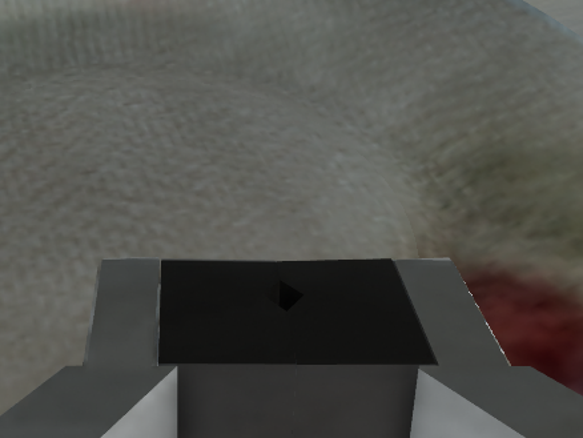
Query: Which of these two is further from the camera: the spot at (272, 156), the spot at (69, 344)?
Result: The spot at (272, 156).
Query: Check: the spot at (467, 269) nearer than 30 cm to camera? Answer yes or no.
Result: Yes.
Query: Depth-wise, which is further back, the spot at (266, 179) or the spot at (56, 381)?
Result: The spot at (266, 179).
Query: Along the viewing direction, how far away is the spot at (376, 87)?
Result: About 21.1 cm.
Query: What's the 3D distance the spot at (266, 179) to the spot at (467, 269)?
Result: About 4.3 cm.
Query: how far away is the spot at (399, 396) from the spot at (69, 344)
Result: About 9.5 cm.
Query: What is the Euclidean distance between the spot at (56, 381) and the spot at (376, 87)?
Result: About 15.9 cm.
Query: How far into the scene is the spot at (399, 396), counting from the camera?
Result: About 6.7 cm.
